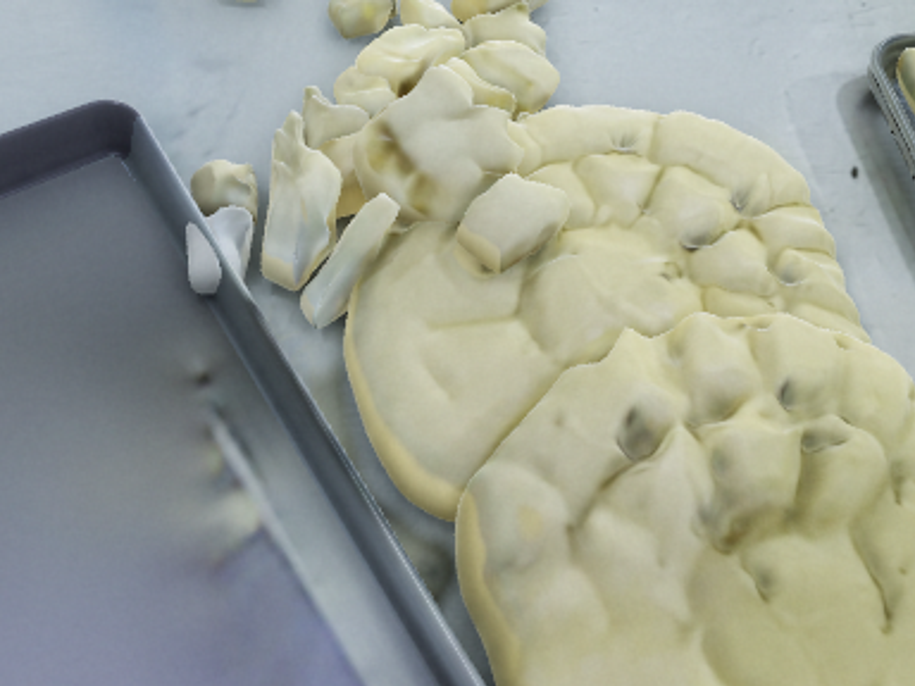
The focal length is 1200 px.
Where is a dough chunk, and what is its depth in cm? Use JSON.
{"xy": [294, 217], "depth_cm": 77.2}
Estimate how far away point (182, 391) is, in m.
0.764
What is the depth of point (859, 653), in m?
0.631
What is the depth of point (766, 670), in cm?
62.5
